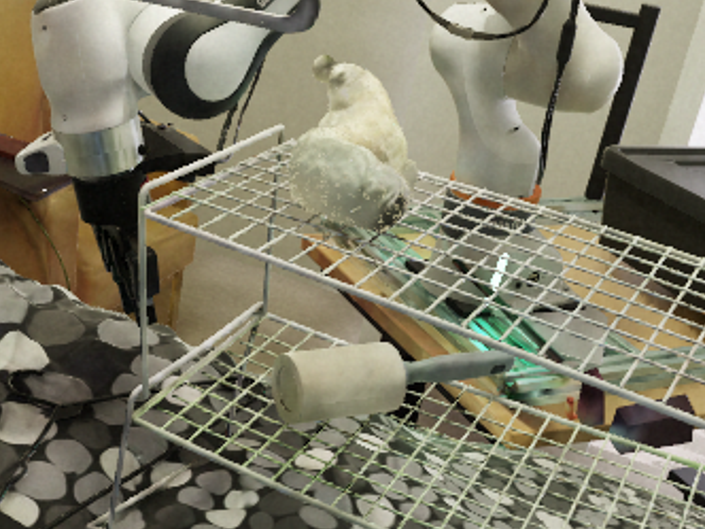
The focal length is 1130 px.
> Pixel [353, 510] or the cream plush animal at [362, 173]: which one is nearer the camera?
[A] the cream plush animal at [362, 173]
[B] pixel [353, 510]
[A]
> What's the depth to pixel [665, 253]?
[A] 36.6 inches
[B] 53.2 inches
[C] 25.1 inches
[A]
> what is the distance from camera to pixel [156, 355] minus the distance to the lint roller at [359, 391]
[A] 3.3 inches
[B] 6.9 inches
[C] 14.6 inches
[C]
> Need the farther of pixel [506, 41] and pixel [625, 88] from the camera.
[A] pixel [506, 41]
[B] pixel [625, 88]
[B]
> Please determine how far apart the cream plush animal at [362, 173] and the lint roller at [359, 391] are.
[A] 1.9 inches
[B] 0.9 inches
[C] 8.3 inches
[D] 4.0 inches
[C]
> Is pixel [162, 449] less than 100 inches out from the lens?
[A] No
[B] Yes
[B]
> I'd like the distance from the camera to pixel [444, 143].
[A] 213.1 inches
[B] 109.1 inches
[B]
